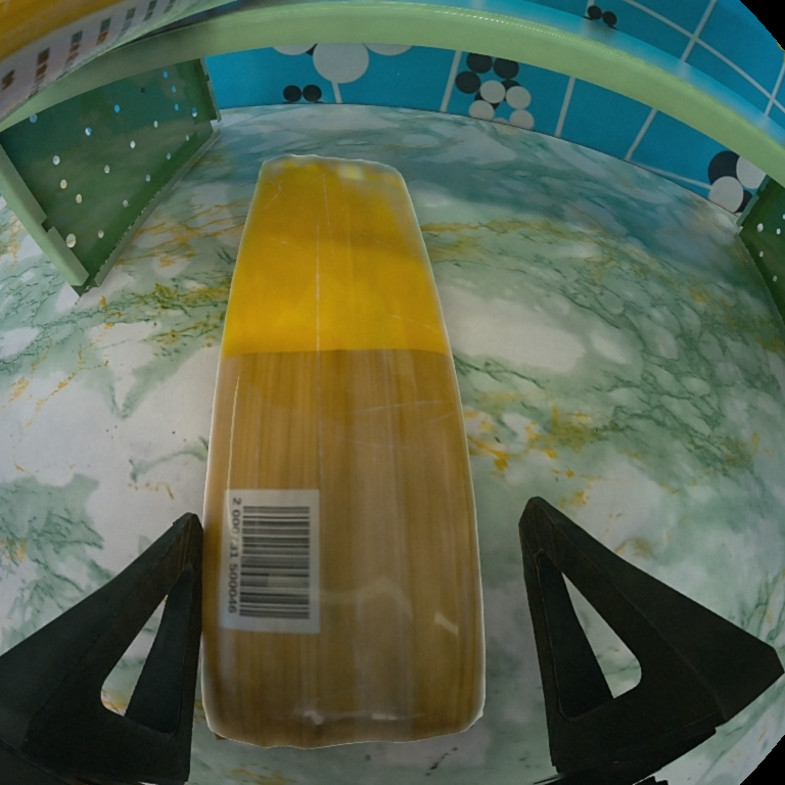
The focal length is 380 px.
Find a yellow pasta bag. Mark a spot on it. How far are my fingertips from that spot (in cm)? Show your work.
Where the fingertips would meet: at (364, 531), depth ≈ 9.8 cm
Yellow pasta bag: at (311, 605), depth ≈ 8.5 cm
Ahead = object depth - fingertip depth = 8.5 - 9.8 = -1.3 cm
Right of the fingertips ≈ -1.4 cm
Down from the fingertips ≈ 1.6 cm
Distance = sqrt(ahead^2 + right^2 + down^2) = sqrt((-1.3)^2 + (-1.4)^2 + 1.6^2) = 2.5 cm
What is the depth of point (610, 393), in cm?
14.4
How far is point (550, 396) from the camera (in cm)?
14.6
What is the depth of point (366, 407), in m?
0.110
